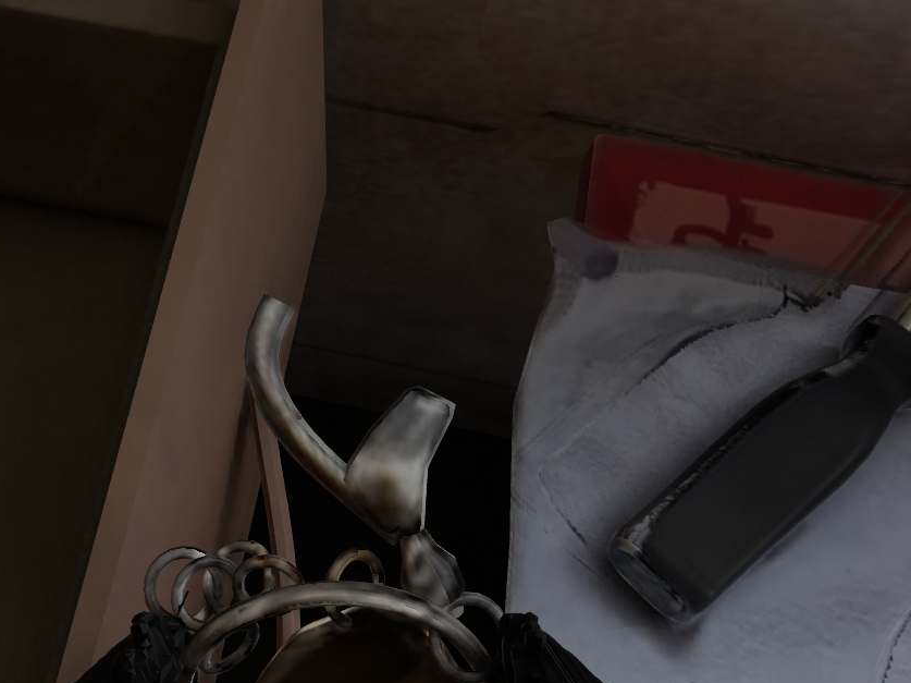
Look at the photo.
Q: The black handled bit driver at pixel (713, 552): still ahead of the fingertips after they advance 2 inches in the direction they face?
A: yes
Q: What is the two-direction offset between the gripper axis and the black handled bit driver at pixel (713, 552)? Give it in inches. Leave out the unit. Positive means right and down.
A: (+3.9, +3.6)
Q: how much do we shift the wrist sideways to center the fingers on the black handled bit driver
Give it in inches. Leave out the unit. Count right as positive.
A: +3.9
